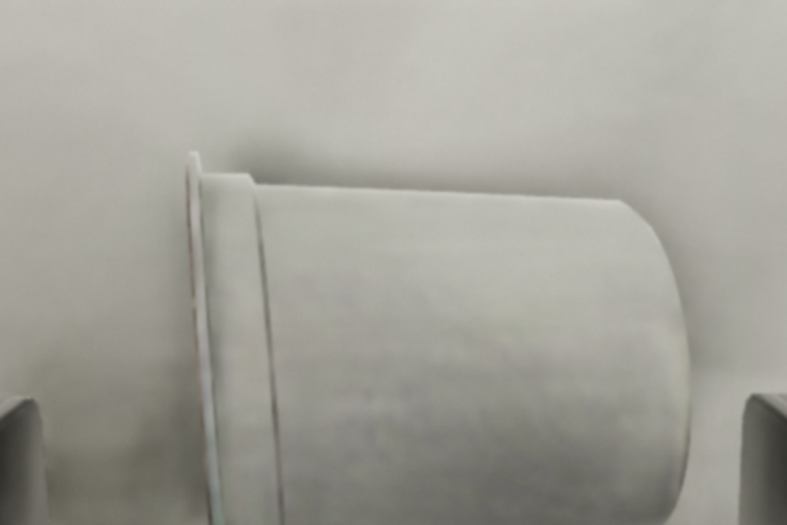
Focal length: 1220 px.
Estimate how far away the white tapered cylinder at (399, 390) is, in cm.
11.0
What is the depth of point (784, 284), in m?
0.14
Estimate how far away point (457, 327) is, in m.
0.11
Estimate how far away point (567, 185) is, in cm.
14.0
